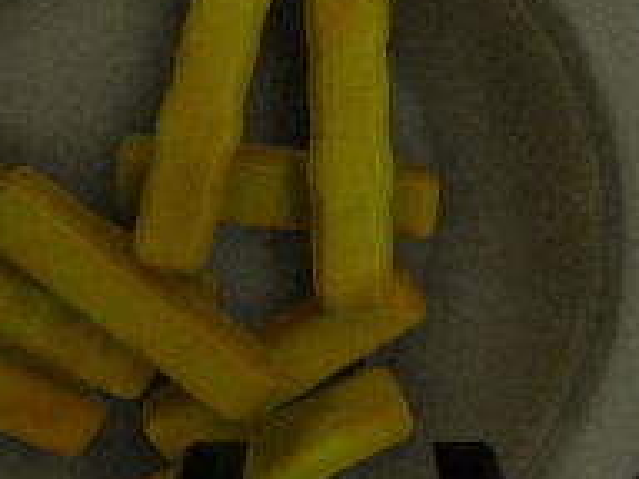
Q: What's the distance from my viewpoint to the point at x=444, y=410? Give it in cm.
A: 20.4 cm.
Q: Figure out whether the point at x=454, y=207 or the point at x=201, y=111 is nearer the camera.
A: The point at x=201, y=111.
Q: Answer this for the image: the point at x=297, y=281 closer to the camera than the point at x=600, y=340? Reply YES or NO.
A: NO.
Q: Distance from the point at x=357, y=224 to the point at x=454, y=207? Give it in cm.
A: 3.1 cm.
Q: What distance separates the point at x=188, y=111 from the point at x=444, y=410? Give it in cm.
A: 7.3 cm.
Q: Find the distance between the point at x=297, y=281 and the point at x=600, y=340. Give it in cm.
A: 5.6 cm.
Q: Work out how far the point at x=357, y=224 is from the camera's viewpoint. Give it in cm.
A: 17.6 cm.
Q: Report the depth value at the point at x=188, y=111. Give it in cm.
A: 17.2 cm.
